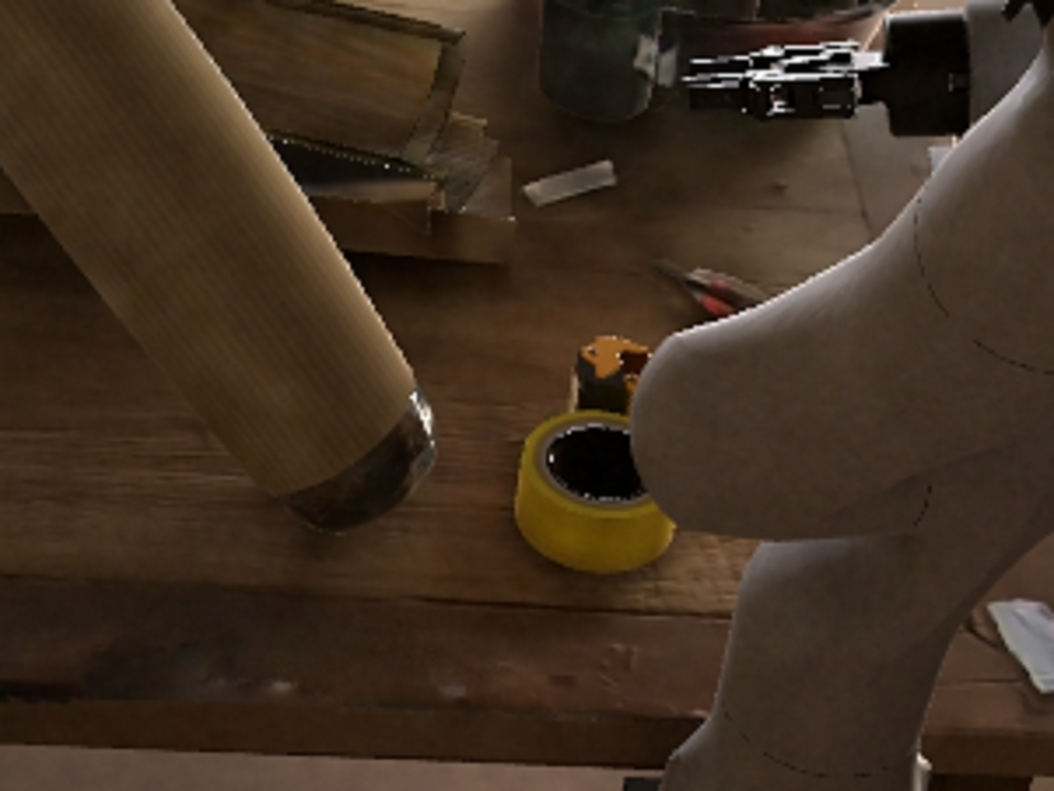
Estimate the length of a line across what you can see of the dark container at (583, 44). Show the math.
Physical span ~ 9.8 cm
Edges: (540, 38), (654, 54)
Span in the image = sqrt((654 - 540)**2 + (54 - 38)**2) = 115 px
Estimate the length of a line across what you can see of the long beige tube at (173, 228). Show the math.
Physical span ~ 13.8 cm
Edges: (94, 288), (276, 152)
Span in the image = sqrt((276 - 94)**2 + (288 - 152)**2) = 227 px
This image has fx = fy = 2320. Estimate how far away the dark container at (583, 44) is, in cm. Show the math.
Depth = focal length * physical span / span in the image = 2320 * 9.8 / 115 = 197.7 cm
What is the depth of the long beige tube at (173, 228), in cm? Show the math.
Depth = focal length * physical span / span in the image = 2320 * 13.8 / 227 = 141.0 cm
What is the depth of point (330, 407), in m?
1.444
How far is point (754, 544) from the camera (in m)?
1.566
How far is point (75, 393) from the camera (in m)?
1.623
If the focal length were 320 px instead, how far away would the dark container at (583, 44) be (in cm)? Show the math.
Depth = focal length * physical span / span in the image = 320 * 9.8 / 115 = 27.3 cm
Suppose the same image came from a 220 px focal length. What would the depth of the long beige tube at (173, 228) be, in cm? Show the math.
Depth = focal length * physical span / span in the image = 220 * 13.8 / 227 = 13.4 cm
